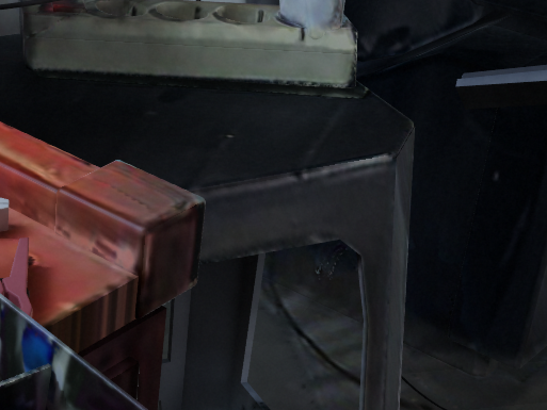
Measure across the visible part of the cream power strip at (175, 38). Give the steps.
True span ≈ 23.5 cm
Endpoints: (20, 30), (357, 49)
Span in the image = √((357 - 20)² + (49 - 30)²) = 338 px
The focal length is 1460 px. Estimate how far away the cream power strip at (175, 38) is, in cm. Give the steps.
Distance from the camera = focal length · true span / span in the image = 1460 · 23.5 / 338 = 101.5 cm
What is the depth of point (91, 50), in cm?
103.5
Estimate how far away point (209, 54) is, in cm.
102.8
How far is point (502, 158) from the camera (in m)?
1.425
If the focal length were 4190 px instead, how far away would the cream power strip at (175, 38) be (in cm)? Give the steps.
Distance from the camera = focal length · true span / span in the image = 4190 · 23.5 / 338 = 291.3 cm
